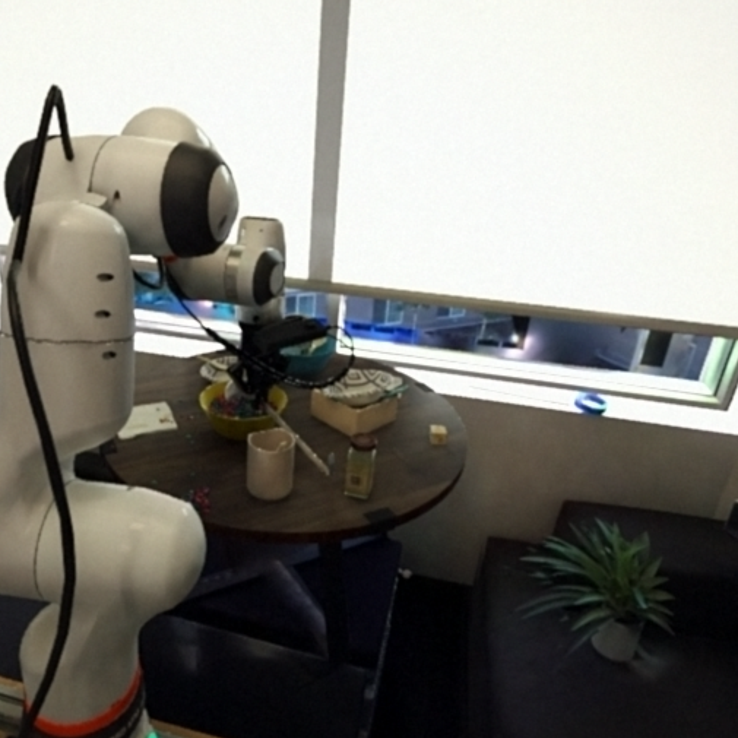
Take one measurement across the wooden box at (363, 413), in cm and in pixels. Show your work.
Physical span ≈ 18.3 cm
Edge pixels: (311, 410), (396, 416)
Apparent span = √((396 − 311)² + (416 − 410)²) = 85 px
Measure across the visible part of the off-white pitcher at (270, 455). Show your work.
Physical span ≈ 12.3 cm
Edge pixels: (268, 500), (272, 429)
Apparent span = √((272 − 268)² + (500 − 429)²) = 71 px
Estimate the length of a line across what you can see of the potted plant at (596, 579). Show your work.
Physical span ≈ 33.4 cm
Edge pixels: (593, 645), (600, 519)
Apparent span = √((600 − 593)² + (645 − 519)²) = 126 px
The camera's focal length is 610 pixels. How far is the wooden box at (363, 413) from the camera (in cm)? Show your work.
Depth = focal length × physical span / apparent span = 610 × 18.3 / 85 = 131.3 cm
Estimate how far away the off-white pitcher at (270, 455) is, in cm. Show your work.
Depth = focal length × physical span / apparent span = 610 × 12.3 / 71 = 105.7 cm
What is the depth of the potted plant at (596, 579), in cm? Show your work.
Depth = focal length × physical span / apparent span = 610 × 33.4 / 126 = 161.7 cm
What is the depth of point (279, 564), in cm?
149.5
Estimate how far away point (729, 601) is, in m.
1.616
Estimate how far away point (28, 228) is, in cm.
45.1
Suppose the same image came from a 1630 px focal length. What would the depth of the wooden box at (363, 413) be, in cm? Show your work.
Depth = focal length × physical span / apparent span = 1630 × 18.3 / 85 = 350.9 cm
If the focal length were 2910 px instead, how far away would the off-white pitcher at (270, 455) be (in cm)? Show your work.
Depth = focal length × physical span / apparent span = 2910 × 12.3 / 71 = 504.1 cm
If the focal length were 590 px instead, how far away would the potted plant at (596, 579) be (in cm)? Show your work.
Depth = focal length × physical span / apparent span = 590 × 33.4 / 126 = 156.4 cm
